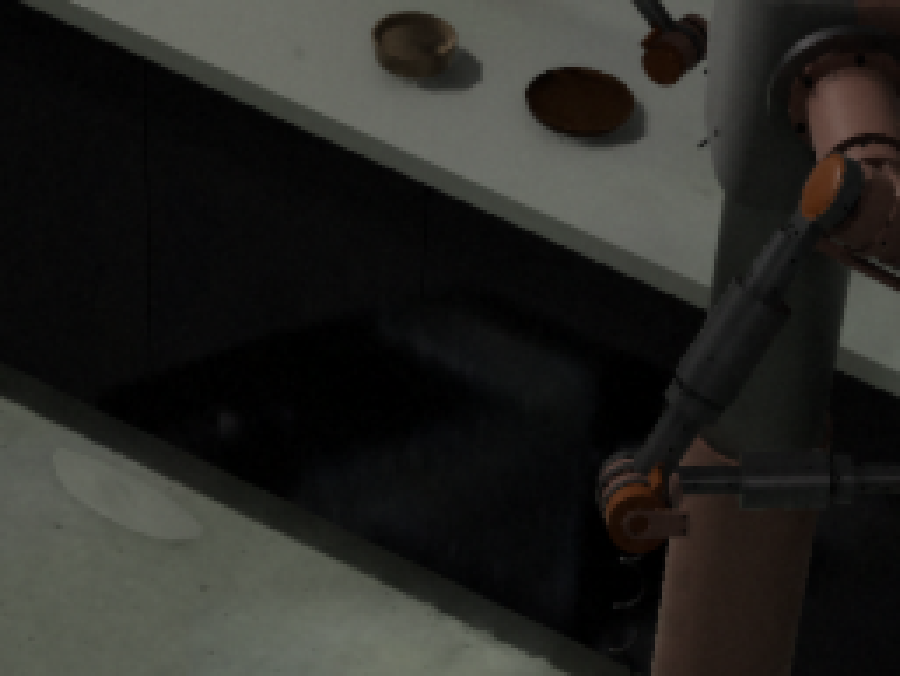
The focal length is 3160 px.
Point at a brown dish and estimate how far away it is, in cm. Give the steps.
Position in the image: (548, 96)
Opposite edges: (525, 101), (633, 101)
Span in the image = 633 - 525 = 108 px
Actual span ~ 14.3 cm
Depth = focal length * actual span / span in the image = 3160 * 14.3 / 108 = 418.4 cm
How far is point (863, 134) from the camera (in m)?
3.106
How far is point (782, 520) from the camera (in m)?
3.780
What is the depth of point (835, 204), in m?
3.027
